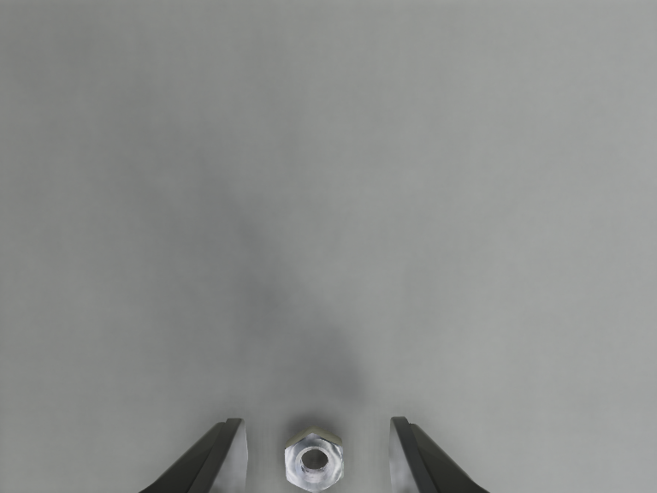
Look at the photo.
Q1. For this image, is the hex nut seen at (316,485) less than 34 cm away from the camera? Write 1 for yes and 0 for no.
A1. 1

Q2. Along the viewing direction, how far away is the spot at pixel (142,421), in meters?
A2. The spot at pixel (142,421) has a depth from the camera of 0.164 m.

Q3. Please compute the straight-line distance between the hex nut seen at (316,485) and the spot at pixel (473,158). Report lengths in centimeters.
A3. The 3D distance between the hex nut seen at (316,485) and the spot at pixel (473,158) comes to 7.8 cm.

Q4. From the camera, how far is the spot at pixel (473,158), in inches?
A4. From where the picture was taken, the spot at pixel (473,158) is about 6.0 in away.

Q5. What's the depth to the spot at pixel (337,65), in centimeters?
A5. From where the picture was taken, the spot at pixel (337,65) is about 15.1 cm away.

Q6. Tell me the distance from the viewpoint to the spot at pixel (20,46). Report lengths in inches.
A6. The spot at pixel (20,46) appears at a camera distance of 5.9 in.

